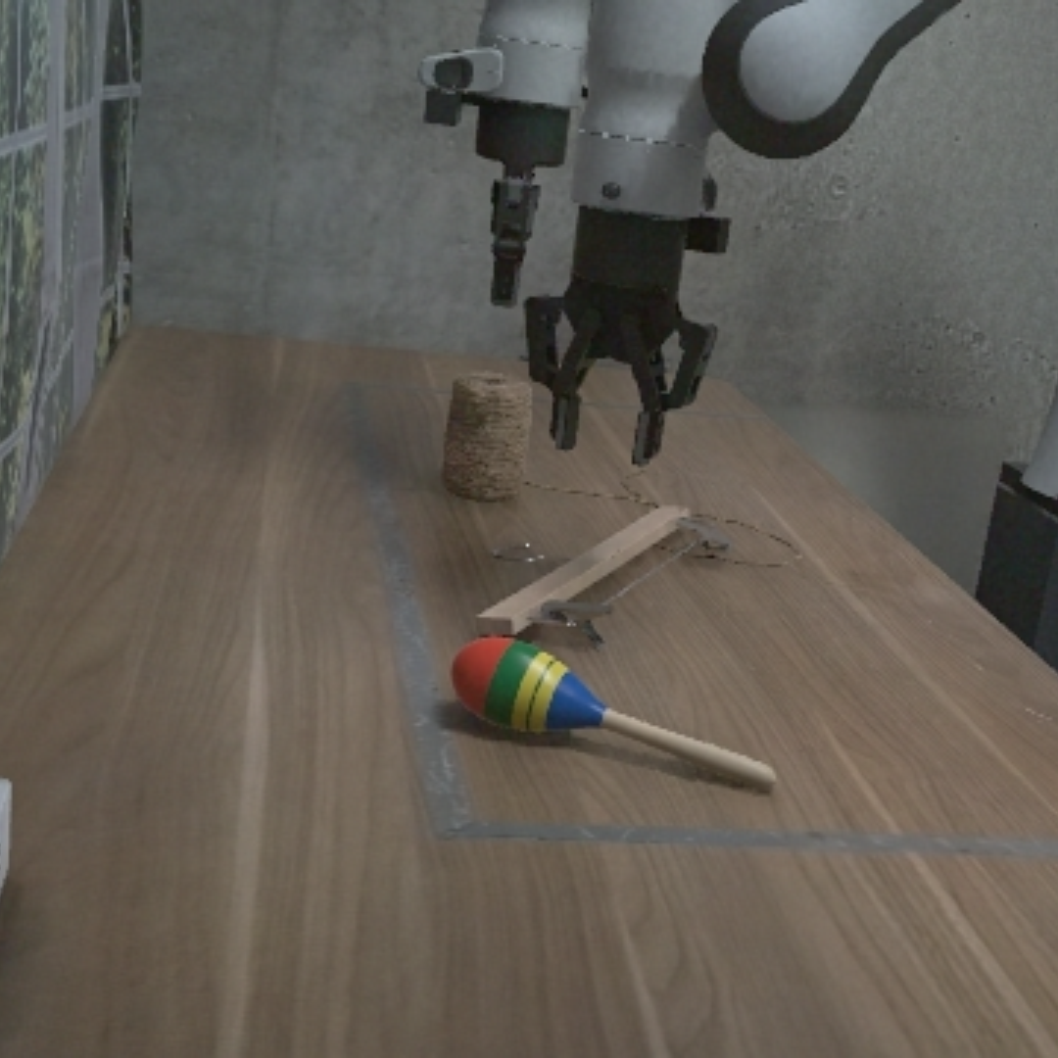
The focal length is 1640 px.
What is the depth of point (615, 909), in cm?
77.0
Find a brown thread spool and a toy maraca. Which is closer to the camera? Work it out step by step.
Brown thread spool: pixel (501, 407), depth ≈ 136.5 cm
Toy maraca: pixel (489, 683), depth ≈ 92.9 cm
Compare the depths: 92.9 < 136.5
Closer: toy maraca
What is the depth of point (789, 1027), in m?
0.69
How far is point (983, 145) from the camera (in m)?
2.08
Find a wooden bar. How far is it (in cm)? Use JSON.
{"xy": [580, 571], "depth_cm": 119.0}
